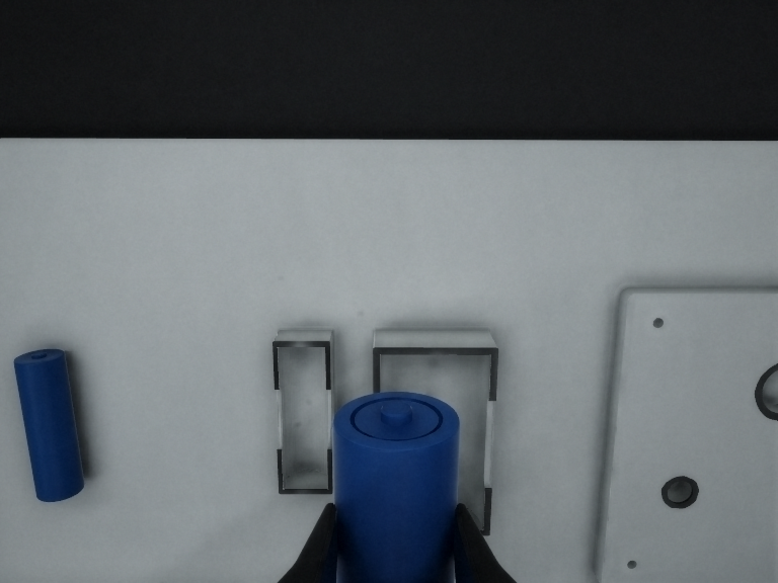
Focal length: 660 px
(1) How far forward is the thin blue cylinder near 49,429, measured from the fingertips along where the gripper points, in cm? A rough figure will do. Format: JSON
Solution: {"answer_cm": 4}
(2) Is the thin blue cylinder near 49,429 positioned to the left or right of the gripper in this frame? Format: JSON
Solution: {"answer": "left"}
